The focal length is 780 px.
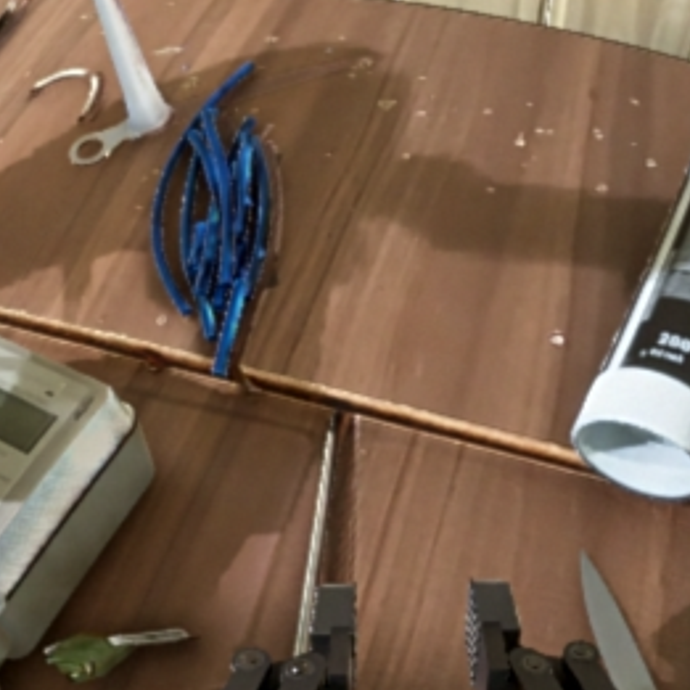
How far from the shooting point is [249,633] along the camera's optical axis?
0.818ft

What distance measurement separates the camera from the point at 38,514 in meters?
0.23

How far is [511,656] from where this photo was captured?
13.7 centimetres

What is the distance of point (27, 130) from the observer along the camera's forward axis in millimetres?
396

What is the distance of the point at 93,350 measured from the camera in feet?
1.10

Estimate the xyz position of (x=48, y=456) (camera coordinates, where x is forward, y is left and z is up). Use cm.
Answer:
(23.7, 9.5, -3.4)

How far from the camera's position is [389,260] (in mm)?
332

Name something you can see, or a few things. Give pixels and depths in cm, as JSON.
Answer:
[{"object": "white nozzle", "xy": [146, 122], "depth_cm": 37.8}]

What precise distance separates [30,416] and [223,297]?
102 millimetres

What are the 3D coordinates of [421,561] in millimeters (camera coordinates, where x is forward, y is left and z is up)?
(268, -27, -77)

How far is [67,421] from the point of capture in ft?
0.81

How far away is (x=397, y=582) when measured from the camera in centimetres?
26.3
